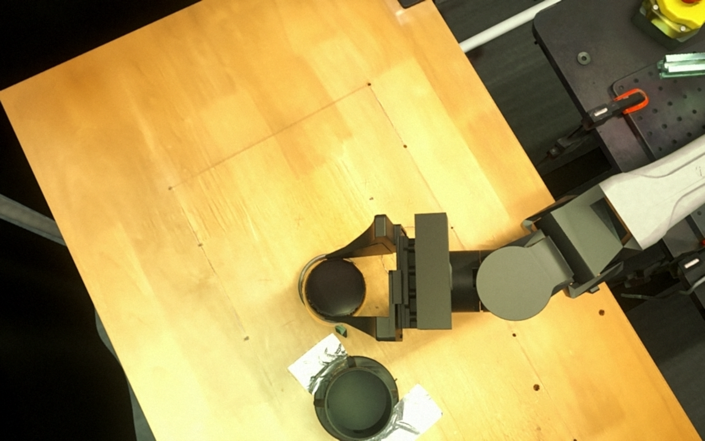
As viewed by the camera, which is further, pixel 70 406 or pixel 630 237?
pixel 70 406

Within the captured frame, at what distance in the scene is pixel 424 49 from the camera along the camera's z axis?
87.3 cm

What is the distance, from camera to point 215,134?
0.83m

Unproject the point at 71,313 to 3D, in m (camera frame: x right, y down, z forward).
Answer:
(-0.666, 0.220, 1.462)

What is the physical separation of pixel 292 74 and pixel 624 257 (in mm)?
515

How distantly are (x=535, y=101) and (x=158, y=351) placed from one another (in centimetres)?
138.2

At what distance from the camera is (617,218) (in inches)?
68.06

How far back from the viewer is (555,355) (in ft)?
2.59

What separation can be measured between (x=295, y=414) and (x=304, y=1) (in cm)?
56.3

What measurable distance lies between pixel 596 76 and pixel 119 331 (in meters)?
0.74

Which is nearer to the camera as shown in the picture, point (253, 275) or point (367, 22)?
point (253, 275)

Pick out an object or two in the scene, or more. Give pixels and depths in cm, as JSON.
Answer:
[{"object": "jar", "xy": [324, 283], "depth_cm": 64.0}, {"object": "black cup holder", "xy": [361, 387], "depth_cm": 76.7}]

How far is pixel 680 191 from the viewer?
496mm

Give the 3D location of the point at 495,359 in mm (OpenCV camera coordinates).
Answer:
(182, 177, 785)

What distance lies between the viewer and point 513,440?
76.5 cm

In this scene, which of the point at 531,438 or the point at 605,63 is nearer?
the point at 531,438

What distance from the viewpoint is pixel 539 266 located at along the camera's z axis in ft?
1.52

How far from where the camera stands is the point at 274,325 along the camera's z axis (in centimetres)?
78.3
